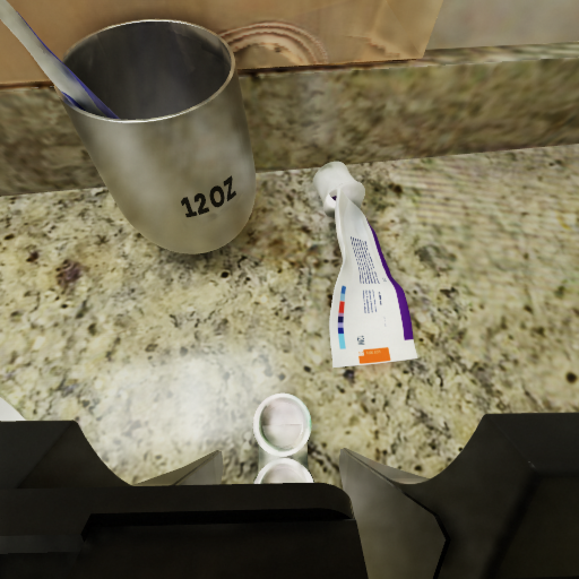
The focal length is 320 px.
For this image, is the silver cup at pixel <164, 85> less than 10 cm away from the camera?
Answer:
no
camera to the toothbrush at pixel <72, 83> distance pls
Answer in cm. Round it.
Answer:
12 cm
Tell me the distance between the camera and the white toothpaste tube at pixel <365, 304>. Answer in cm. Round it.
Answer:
21 cm
